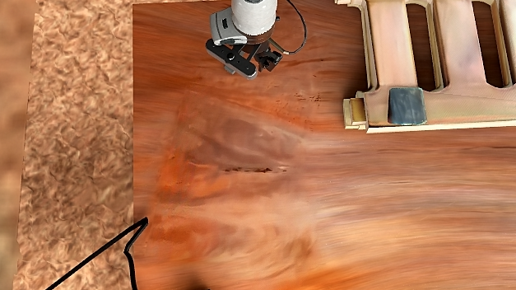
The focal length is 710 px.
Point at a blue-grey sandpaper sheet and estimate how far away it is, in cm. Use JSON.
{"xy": [406, 105], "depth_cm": 155.3}
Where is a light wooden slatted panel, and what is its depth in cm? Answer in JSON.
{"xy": [462, 48], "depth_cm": 159.5}
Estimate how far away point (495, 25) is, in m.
1.667
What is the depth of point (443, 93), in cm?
156.2
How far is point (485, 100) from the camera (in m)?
1.548
